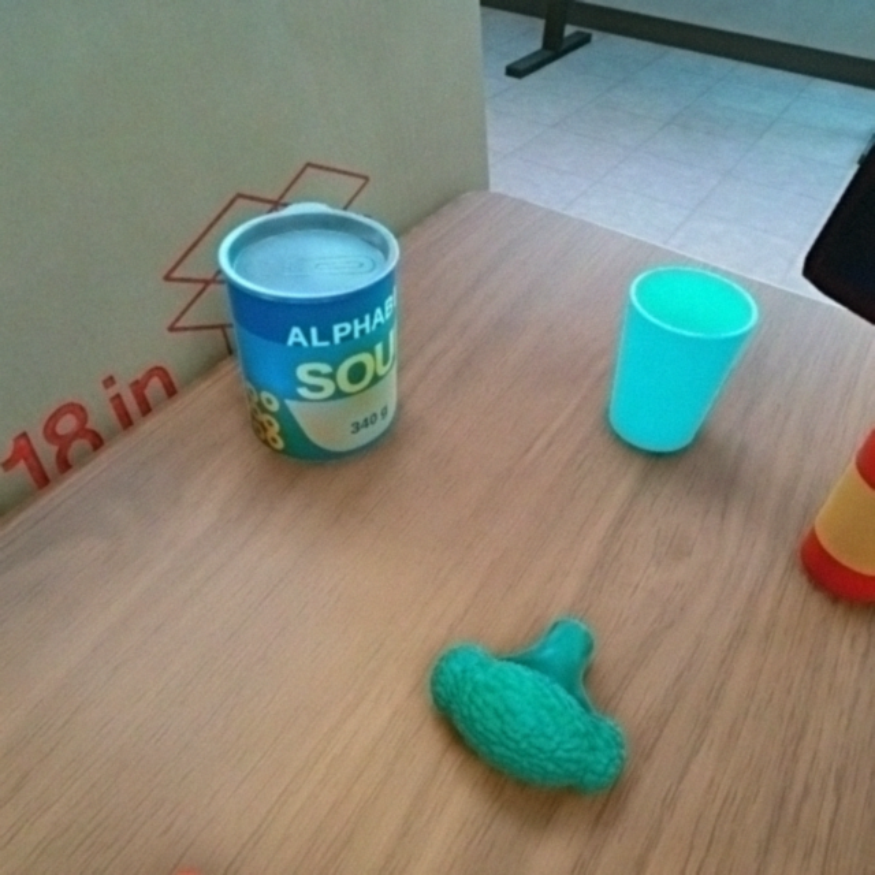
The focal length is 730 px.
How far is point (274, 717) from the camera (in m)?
0.221
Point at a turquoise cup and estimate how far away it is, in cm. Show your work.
Pixel: (665, 358)
Endpoints: (620, 437), (710, 273)
Apparent span = √((710 − 620)² + (437 − 273)²) = 187 px
Physical span ≈ 7.6 cm
Distance from the camera = focal length × physical span / apparent span = 730 × 7.6 / 187 = 29.7 cm
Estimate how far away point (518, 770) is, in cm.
19.7
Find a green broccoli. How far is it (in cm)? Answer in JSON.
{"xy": [555, 723], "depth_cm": 19.4}
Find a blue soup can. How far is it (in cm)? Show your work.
Pixel: (304, 405)
Endpoints: (242, 371), (396, 363)
Apparent span = √((396 − 242)² + (371 − 363)²) = 154 px
Physical span ≈ 6.0 cm
Distance from the camera = focal length × physical span / apparent span = 730 × 6.0 / 154 = 28.4 cm
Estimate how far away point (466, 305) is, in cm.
38.8
